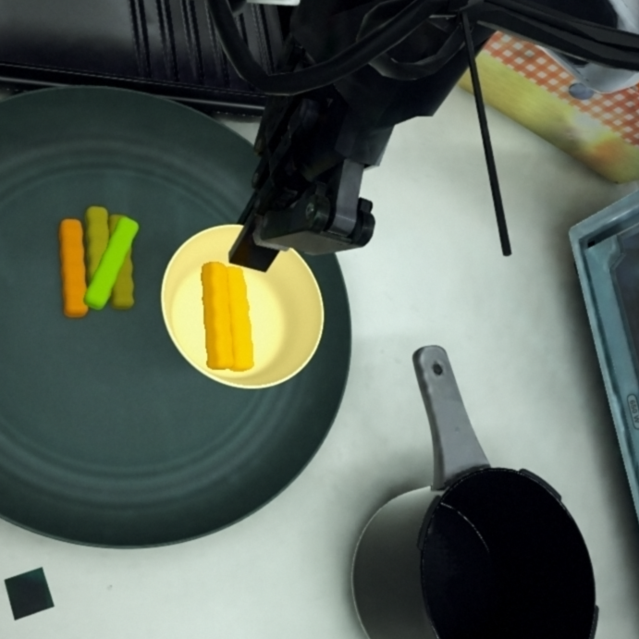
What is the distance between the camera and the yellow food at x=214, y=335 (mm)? About 369 mm from the camera.
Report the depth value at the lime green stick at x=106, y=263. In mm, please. 394 mm.
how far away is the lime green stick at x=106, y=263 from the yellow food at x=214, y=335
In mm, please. Roughly 75 mm.
